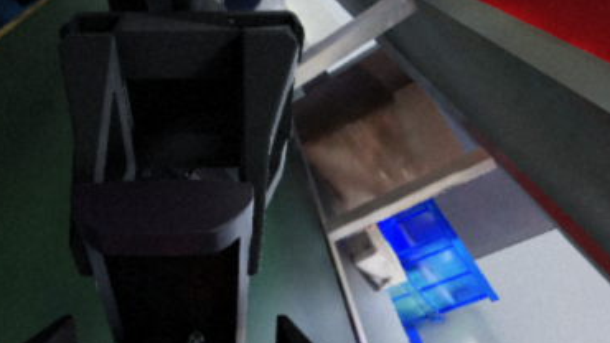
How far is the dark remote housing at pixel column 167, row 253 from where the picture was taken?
Roughly 78 mm from the viewpoint.
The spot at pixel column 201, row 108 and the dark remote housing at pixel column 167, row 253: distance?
Just about 109 mm.
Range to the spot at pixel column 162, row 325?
It's roughly 119 mm from the lens.
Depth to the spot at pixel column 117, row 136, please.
That's 131 mm.
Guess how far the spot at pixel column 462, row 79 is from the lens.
908 mm from the camera.
